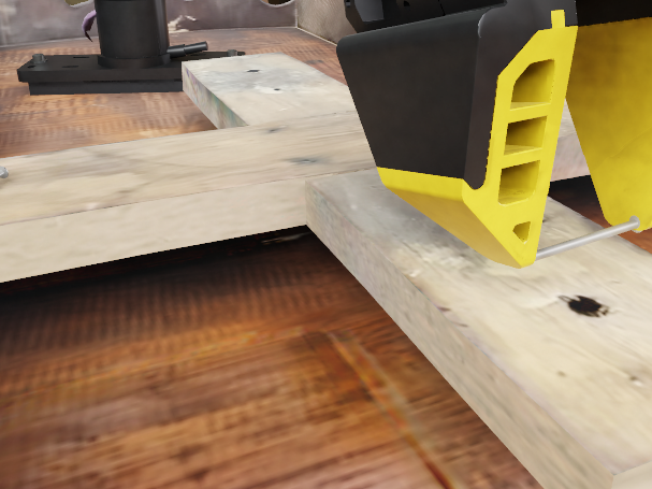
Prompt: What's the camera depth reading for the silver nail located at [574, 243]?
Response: Relative to the camera, the silver nail located at [574, 243] sits at a depth of 0.183 m.

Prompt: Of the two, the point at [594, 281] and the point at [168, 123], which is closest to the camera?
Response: Of the point at [594, 281] and the point at [168, 123], the lower depth value goes to the point at [594, 281].

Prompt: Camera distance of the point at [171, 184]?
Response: The point at [171, 184] is at a depth of 0.271 m.

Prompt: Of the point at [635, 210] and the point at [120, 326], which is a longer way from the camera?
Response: Of the point at [635, 210] and the point at [120, 326], the one sitting further away is the point at [120, 326].

